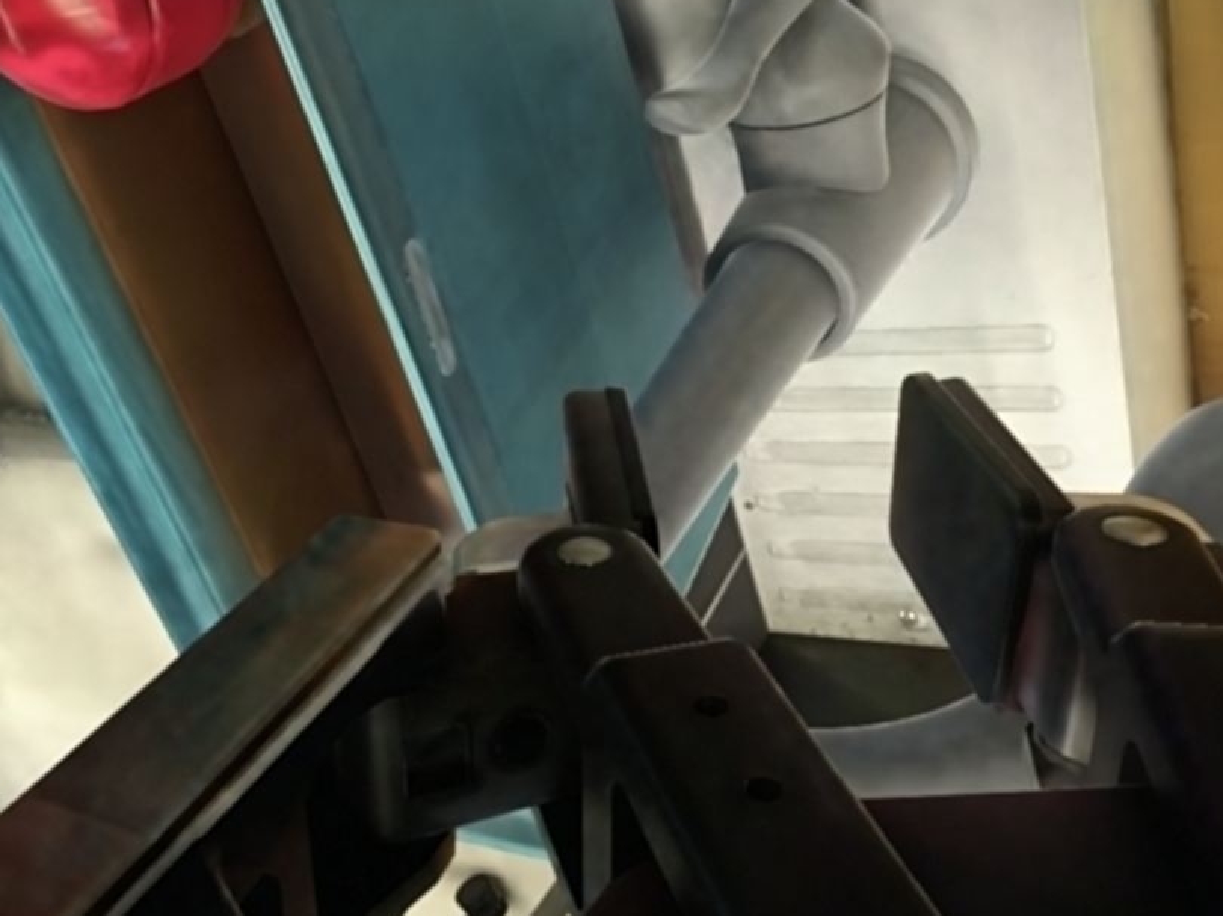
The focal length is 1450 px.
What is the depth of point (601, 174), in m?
0.308
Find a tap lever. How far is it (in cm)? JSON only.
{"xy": [794, 52], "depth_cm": 29.4}
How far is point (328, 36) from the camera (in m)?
0.226
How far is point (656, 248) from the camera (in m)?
0.331
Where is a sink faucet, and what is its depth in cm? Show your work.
Pixel: (800, 304)
Endpoints: (663, 358), (759, 425)
Span in the image = sqrt((759 - 663)^2 + (425 - 358)^2) = 117 px
Real span ≈ 2.2 cm
Depth = focal length * real span / span in the image = 1450 * 2.2 / 117 = 27.3 cm
